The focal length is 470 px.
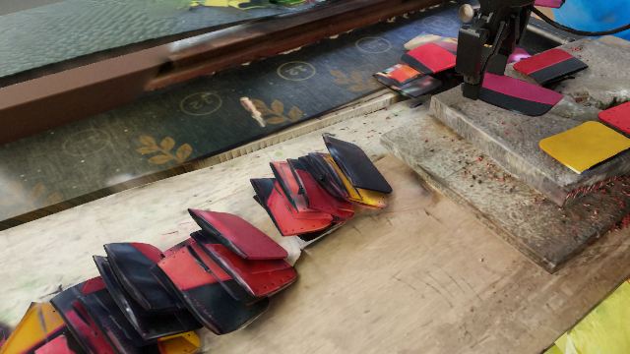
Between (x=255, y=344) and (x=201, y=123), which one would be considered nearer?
(x=255, y=344)

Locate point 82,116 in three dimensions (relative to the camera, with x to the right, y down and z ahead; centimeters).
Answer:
(-38.5, -10.0, 77.3)

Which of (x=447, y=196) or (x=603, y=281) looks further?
(x=447, y=196)

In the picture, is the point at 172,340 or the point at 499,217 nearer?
the point at 172,340

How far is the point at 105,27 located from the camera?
2.991 ft

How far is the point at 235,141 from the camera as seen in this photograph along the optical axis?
71.6 centimetres

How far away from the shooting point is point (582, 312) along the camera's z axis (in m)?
0.474

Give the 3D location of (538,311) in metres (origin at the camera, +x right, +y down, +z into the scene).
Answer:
(0.228, 0.137, 0.476)

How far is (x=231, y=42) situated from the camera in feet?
2.819

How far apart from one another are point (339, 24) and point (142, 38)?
0.388 m

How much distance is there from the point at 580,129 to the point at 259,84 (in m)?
0.517

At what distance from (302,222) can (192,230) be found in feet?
0.496

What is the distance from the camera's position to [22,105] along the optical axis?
2.337 ft

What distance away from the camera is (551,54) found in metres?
0.787

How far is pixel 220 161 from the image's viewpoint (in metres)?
0.699

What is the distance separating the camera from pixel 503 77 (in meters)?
0.625

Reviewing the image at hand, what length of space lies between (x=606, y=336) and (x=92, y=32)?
0.939 meters

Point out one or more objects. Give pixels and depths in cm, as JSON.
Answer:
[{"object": "red grey leather panel", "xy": [563, 66], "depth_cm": 75.2}, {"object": "grey slab", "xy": [550, 239], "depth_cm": 52.8}, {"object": "yellow leather panel", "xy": [584, 139], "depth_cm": 61.2}]
